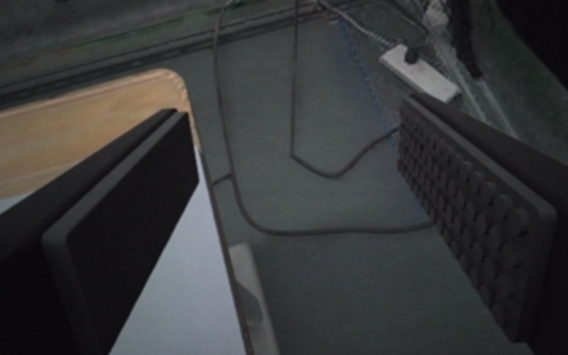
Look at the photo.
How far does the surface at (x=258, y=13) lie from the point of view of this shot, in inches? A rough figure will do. 44 inches
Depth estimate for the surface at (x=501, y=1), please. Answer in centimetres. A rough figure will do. 98 centimetres
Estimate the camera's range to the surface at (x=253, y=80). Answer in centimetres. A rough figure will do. 109 centimetres
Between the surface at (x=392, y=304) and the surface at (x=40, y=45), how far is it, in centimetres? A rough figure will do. 118 centimetres
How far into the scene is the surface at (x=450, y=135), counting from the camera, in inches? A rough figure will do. 3 inches
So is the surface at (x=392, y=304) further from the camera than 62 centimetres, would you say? Yes
